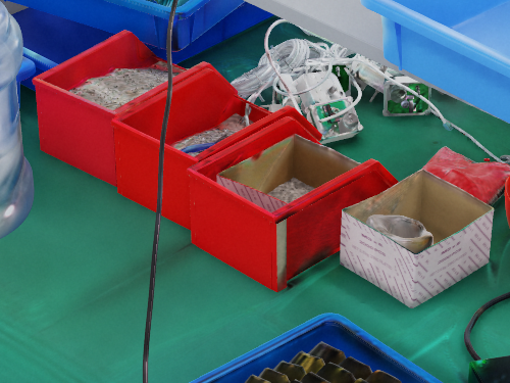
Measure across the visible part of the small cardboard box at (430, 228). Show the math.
Real size ≈ 18.2 cm
Endpoints: (354, 272), (480, 200)
Size in pixels = √((480 - 354)² + (272 - 200)²) = 145 px
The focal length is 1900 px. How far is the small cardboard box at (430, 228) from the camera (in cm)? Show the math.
Depth = focal length × real size / size in pixels = 1900 × 18.2 / 145 = 238.5 cm
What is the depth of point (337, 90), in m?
2.707
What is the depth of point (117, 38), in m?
2.684
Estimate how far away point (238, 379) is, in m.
2.107
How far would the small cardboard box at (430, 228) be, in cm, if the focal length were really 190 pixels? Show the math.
Depth = focal length × real size / size in pixels = 190 × 18.2 / 145 = 23.8 cm
